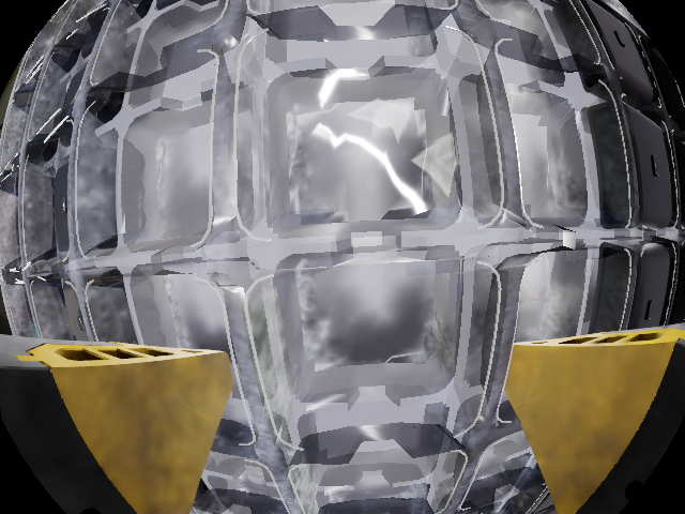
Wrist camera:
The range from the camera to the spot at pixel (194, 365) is 2.2 inches.
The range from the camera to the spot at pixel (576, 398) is 1.5 inches.
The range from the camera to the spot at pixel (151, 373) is 1.6 inches.
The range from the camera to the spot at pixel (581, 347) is 1.6 inches.
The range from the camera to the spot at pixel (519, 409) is 2.4 inches.
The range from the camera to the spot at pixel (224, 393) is 2.7 inches.
